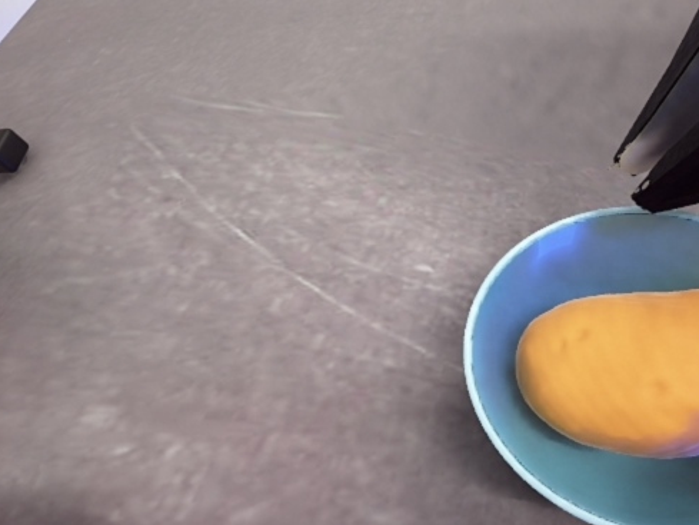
**What is the depth value of the surface at column 555, row 153?**
32.2cm.

**What is the depth value of the surface at column 551, row 226?**
22.4cm.

**What is the depth value of the surface at column 67, row 524?**
28.1cm.

**What is the depth value of the orange brown potato at column 598, row 361?**
18.6cm.

**What is the depth value of the surface at column 283, row 216?**
35.5cm.

**What is the depth value of the surface at column 679, row 398?**
17.1cm.

**Depth of the surface at column 429, row 109 from the viewer?**
37.2cm.

**Next, the distance between the orange brown potato at column 598, row 361 and the surface at column 555, row 153.**
16.8cm.

